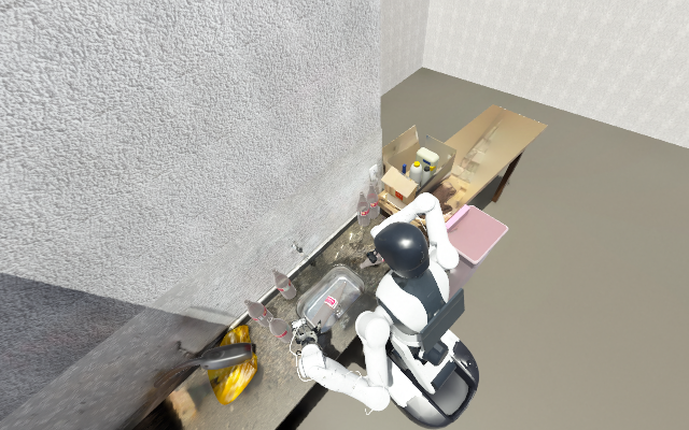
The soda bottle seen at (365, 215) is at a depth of 1.84 metres.
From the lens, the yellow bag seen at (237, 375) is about 1.45 metres away.
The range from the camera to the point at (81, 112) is 0.66 metres.
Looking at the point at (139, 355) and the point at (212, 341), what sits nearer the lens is the point at (139, 355).
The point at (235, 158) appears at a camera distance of 1.03 metres.
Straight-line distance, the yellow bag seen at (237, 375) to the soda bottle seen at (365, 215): 1.16 metres.
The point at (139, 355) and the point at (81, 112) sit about 1.03 metres from each other.
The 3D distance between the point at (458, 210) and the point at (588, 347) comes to 1.54 metres.
